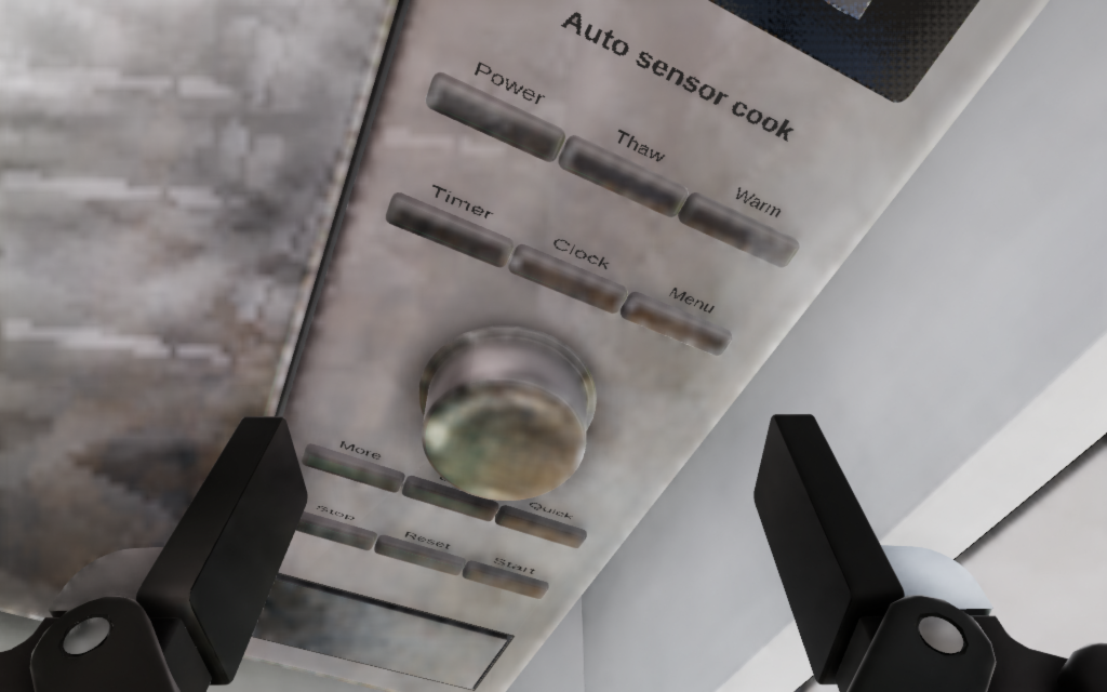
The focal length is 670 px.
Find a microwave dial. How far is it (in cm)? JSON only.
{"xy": [530, 409], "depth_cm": 12.0}
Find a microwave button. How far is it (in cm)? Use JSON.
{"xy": [335, 624], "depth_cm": 17.8}
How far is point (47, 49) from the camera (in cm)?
9.7
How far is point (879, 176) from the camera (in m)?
0.110
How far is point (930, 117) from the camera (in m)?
0.105
